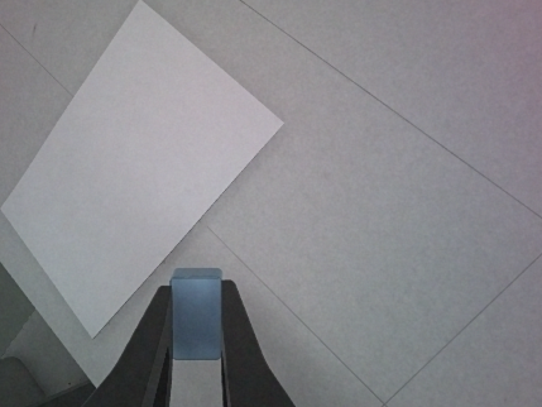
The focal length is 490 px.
> the depth at the white paper sheet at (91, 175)?
1. 21.5 inches 2. 10.3 inches
2
> Must the jaws be moved left so they line up with the white paper sheet?
1. No 2. Yes
2
